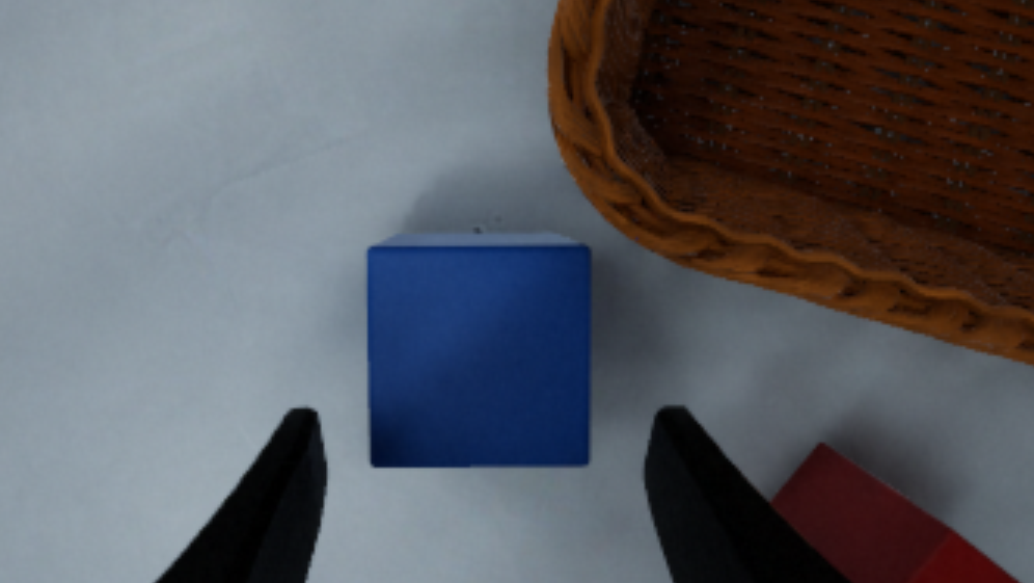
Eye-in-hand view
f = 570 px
I'm about to grab the blue cube located at 440,322. How wide is it? In millimetres, please. Number only.
Answer: 48
depth of the blue cube located at 440,322
In millimetres, please. Number only.
Answer: 123
